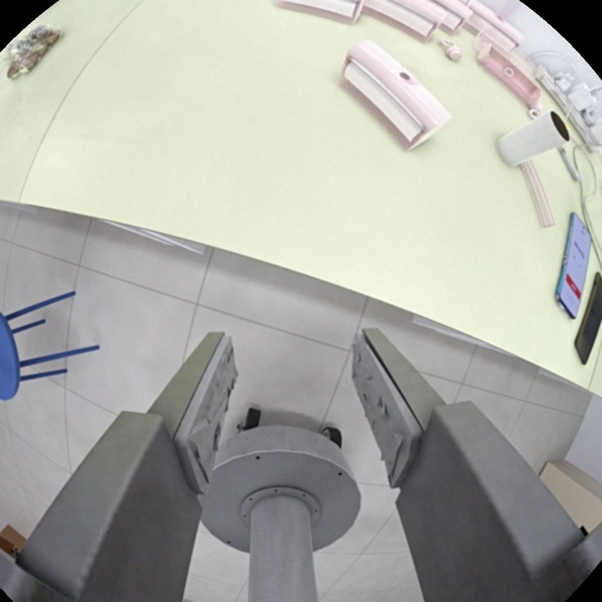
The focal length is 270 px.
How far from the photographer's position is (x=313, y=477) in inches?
26.21

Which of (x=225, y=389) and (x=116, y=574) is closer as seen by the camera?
(x=116, y=574)

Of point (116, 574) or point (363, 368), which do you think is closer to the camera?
point (116, 574)

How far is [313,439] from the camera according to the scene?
749 mm

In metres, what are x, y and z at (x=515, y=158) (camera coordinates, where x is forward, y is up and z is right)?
(0.240, 0.187, 0.275)

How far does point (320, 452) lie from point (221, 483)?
31.0cm

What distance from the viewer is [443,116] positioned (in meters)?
0.18

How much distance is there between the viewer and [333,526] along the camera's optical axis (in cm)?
68.6

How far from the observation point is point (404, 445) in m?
0.04

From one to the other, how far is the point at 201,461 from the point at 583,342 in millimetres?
559

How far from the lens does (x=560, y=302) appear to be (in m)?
0.27

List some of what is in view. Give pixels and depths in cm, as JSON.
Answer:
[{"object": "clear pink tube", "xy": [537, 184], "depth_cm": 24.5}, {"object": "white cylinder", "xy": [521, 148], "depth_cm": 21.8}, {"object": "black phone", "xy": [585, 329], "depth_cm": 27.9}]

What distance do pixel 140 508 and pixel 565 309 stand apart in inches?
19.33

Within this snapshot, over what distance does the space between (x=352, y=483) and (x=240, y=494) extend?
0.34 metres

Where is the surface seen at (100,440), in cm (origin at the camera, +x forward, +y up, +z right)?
(2.4, -1.7, -2.5)

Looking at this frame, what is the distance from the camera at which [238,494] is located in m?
0.65

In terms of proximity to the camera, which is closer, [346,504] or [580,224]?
[580,224]

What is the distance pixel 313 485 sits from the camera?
66.7 cm
